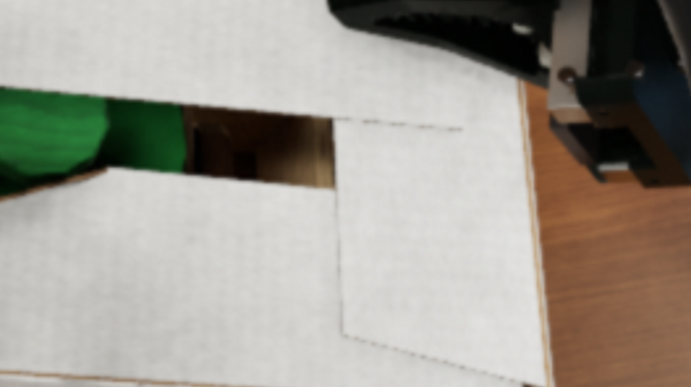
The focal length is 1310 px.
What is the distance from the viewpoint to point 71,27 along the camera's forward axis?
14.75 inches

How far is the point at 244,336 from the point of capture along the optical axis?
1.191 feet

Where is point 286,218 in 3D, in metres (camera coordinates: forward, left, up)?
(0.378, 0.017, -0.007)

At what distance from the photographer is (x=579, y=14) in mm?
327

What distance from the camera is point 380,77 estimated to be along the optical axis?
0.399 m

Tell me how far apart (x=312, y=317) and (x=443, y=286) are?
4.0 centimetres

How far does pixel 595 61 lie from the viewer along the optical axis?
319 millimetres

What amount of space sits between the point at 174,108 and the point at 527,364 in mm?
131

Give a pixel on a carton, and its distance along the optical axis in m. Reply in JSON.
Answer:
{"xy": [129, 1], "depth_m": 0.382}

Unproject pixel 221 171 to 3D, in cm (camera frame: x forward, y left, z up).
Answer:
(43.0, 4.1, 0.7)

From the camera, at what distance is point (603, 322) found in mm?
532

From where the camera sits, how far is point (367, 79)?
39.7 cm

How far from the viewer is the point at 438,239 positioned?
38.9cm
